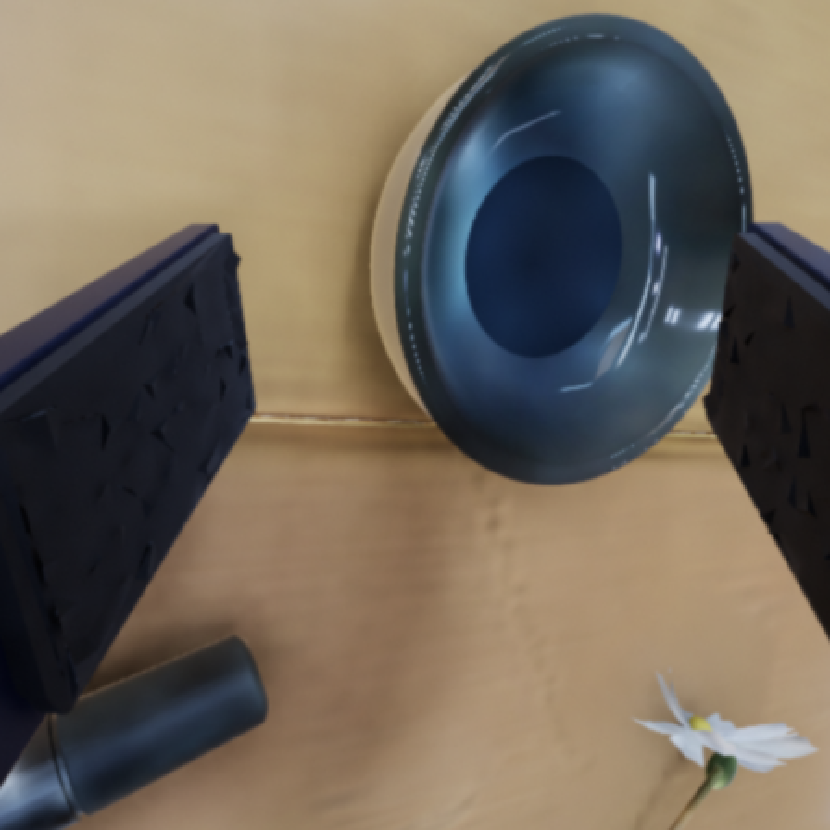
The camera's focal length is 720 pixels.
Input: The gripper must shift which way to line up with the white flower at (690, 740), left or right?
(a) left
(b) right
Output: (b)
Input: Vertically, in the tool's frame, how far is it from the tool tip's line to the white flower at (690, 740)?
(a) down 7 in
(b) up 7 in
Output: (a)
Input: How far ahead along the tool axis is the white flower at (690, 740) from the TCP?
(a) 6 in
(b) 4 in
(c) 3 in
(d) 2 in
Output: (c)
Input: hmm, the surface at (597, 467)... left of my hand or right?
(a) left
(b) right
Output: (b)
